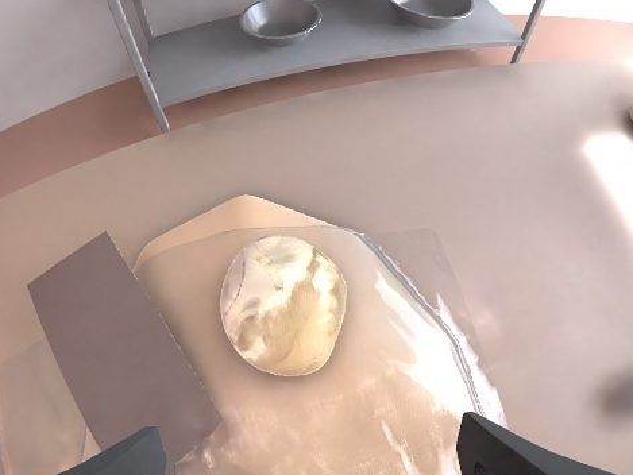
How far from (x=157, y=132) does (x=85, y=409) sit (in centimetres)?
141.0

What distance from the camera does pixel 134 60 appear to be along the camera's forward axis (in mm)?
1102

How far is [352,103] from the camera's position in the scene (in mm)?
428

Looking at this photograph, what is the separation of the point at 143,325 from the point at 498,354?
27.2 cm

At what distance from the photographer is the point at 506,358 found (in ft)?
1.000

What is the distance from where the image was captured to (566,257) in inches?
13.63

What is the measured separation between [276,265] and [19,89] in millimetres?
1846

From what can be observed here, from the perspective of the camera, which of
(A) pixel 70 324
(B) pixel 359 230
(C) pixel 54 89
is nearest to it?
(A) pixel 70 324

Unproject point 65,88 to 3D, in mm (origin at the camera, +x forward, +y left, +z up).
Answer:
(1521, 1103, 677)

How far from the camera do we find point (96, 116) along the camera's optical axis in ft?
4.992

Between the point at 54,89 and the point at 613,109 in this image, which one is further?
the point at 54,89

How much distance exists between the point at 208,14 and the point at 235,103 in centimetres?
42.4

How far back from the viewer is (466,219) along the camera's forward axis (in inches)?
14.31

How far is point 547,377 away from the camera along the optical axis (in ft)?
0.971

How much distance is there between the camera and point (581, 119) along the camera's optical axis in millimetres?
431

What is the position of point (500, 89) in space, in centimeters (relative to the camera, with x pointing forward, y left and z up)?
(44.6, -22.0, 18.2)

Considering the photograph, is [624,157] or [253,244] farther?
[624,157]
